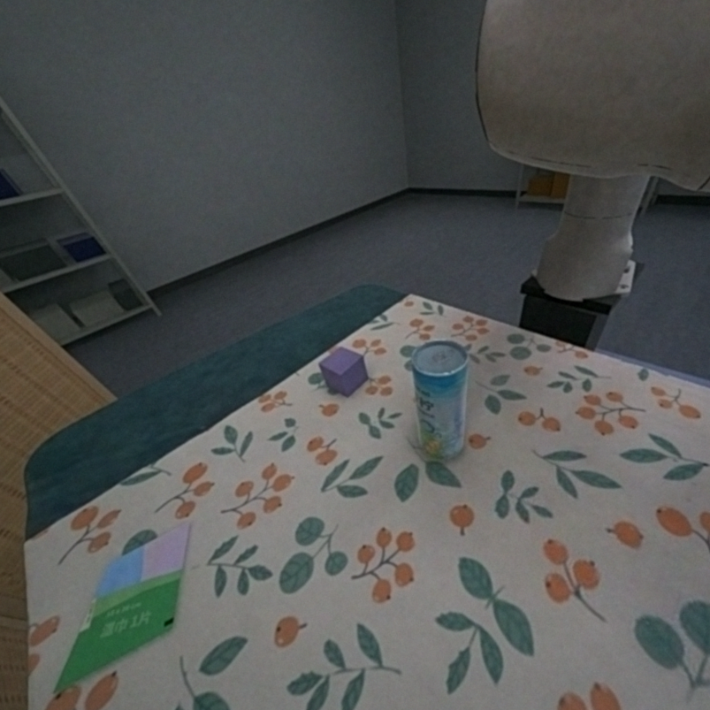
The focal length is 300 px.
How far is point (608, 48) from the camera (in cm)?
12.3
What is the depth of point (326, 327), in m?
0.639
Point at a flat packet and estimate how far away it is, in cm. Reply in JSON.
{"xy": [133, 619], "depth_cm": 28.3}
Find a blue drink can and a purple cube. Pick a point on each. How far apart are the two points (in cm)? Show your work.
Blue drink can: pixel (434, 408), depth ≈ 30.1 cm
Purple cube: pixel (341, 362), depth ≈ 45.5 cm
Offset across the image ≈ 13.2 cm
Depth offset = 45.5 - 30.1 = 15.4 cm
Total distance = √(offset across the image² + depth offset²) = √(13.2² + 15.4²) = 20.3 cm
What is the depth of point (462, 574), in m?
0.278
